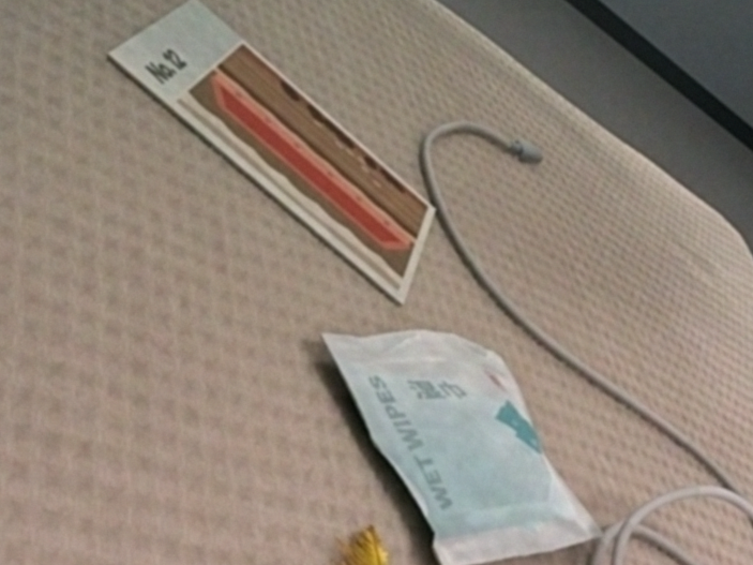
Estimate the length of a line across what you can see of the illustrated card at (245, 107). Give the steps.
Physical span ~ 13.5 cm
Endpoints: (150, 26), (419, 255)
Span in the image = sqrt((419 - 150)**2 + (255 - 26)**2) = 353 px
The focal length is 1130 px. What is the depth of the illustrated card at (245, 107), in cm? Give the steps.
Depth = focal length * physical span / span in the image = 1130 * 13.5 / 353 = 43.2 cm
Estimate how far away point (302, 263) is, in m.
0.40
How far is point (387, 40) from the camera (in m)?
0.59
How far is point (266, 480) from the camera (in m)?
0.32
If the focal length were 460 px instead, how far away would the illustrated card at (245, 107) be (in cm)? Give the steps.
Depth = focal length * physical span / span in the image = 460 * 13.5 / 353 = 17.6 cm
